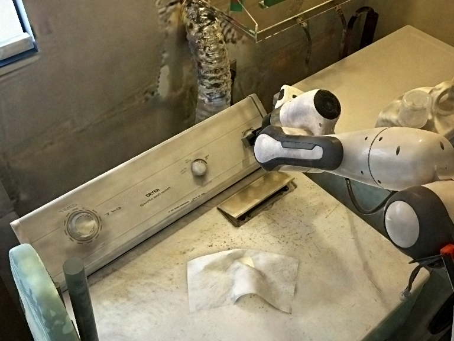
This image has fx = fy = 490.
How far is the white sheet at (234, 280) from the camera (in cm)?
116.1
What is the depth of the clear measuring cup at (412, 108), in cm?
104.8
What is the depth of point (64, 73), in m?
1.279
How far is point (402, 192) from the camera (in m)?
0.708
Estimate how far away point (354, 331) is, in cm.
106.9
